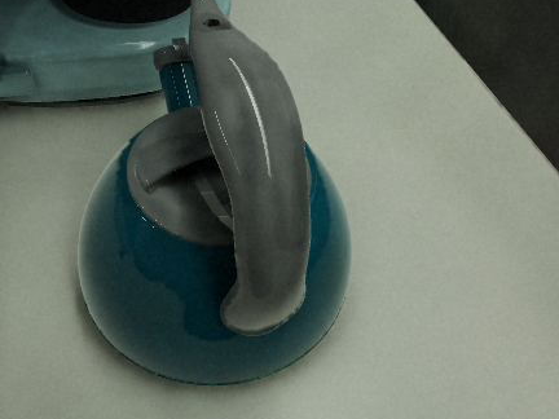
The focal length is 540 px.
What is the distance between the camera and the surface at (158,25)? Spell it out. thirty-two centimetres
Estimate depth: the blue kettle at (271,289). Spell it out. eighteen centimetres
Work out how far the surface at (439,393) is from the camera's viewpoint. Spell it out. twenty-five centimetres
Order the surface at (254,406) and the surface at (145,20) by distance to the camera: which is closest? the surface at (254,406)
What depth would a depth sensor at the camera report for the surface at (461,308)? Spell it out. twenty-seven centimetres
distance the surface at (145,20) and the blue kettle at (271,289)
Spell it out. twenty-one centimetres
